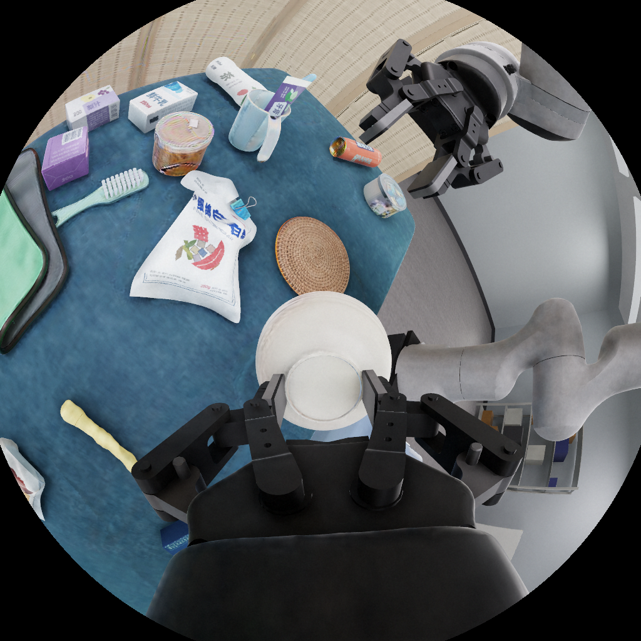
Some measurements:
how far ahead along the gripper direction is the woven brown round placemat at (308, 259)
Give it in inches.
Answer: 9.9 inches.
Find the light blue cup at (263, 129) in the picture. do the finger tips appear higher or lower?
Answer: Lower.
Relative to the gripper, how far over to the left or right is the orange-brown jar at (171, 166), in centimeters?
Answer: 20.3 centimeters to the left.
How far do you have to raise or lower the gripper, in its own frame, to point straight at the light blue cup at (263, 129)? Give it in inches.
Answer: 12.5 inches up.
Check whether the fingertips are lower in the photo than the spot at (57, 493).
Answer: Nope.
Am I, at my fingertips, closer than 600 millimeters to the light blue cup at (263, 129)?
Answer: Yep.
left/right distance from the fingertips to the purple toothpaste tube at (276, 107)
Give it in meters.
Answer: 0.067 meters to the left.
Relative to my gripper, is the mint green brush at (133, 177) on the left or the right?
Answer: Left.
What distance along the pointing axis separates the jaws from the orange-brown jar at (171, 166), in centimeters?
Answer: 12.7 centimeters.
